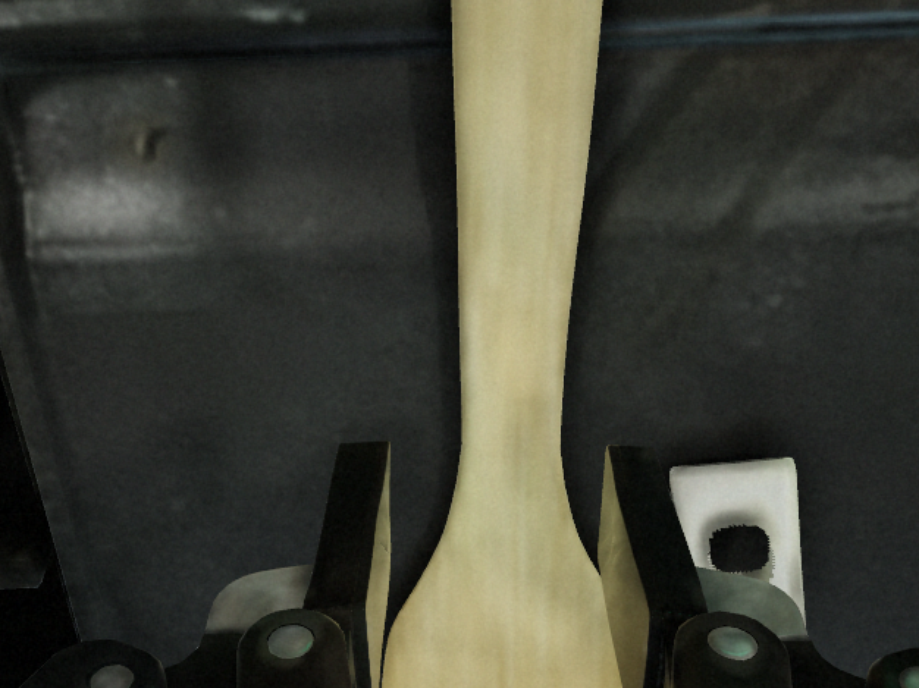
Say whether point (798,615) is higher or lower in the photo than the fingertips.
In the photo, point (798,615) appears lower than the fingertips.
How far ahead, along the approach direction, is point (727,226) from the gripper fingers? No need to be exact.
About 5 cm.
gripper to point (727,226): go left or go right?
That's right.
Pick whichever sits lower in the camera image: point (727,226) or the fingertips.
The fingertips are lower in the camera image.
